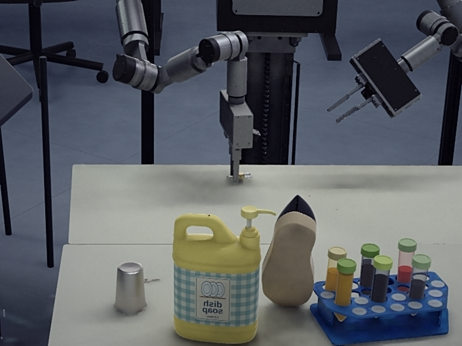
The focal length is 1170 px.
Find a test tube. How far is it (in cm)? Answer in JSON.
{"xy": [420, 277], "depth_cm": 206.7}
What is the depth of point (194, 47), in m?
2.566
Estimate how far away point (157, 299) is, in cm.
215.2
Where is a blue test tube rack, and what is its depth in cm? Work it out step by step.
Location: (360, 315)
Opposite edges: (312, 314), (447, 302)
Size in pixels = sqrt((447 - 312)^2 + (314 - 302)^2) = 136 px
Real size: about 24.1 cm
Depth = focal length * real size / size in pixels = 1170 * 24.1 / 136 = 207.3 cm
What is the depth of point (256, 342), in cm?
202.7
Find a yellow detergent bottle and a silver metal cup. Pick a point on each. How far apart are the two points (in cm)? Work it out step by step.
Yellow detergent bottle: at (208, 304), depth: about 198.3 cm
Silver metal cup: at (124, 295), depth: about 209.1 cm
Gap in the image plane: about 15.2 cm
Depth gap = 209.1 - 198.3 = 10.8 cm
Total distance = sqrt(gap in the image plane^2 + depth gap^2) = sqrt(15.2^2 + 10.8^2) = 18.6 cm
